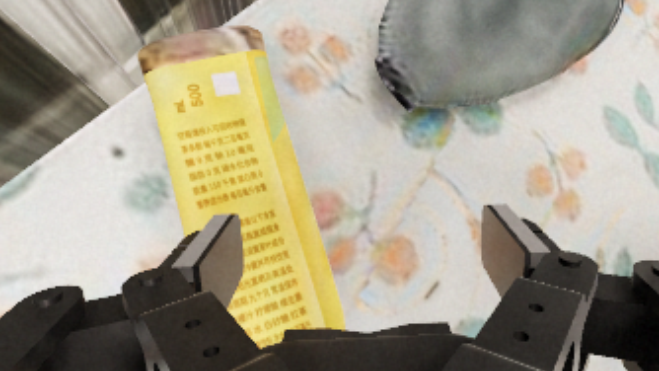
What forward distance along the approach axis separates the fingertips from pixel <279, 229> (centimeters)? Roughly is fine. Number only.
4

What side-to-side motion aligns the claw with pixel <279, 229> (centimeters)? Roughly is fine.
4 to the left

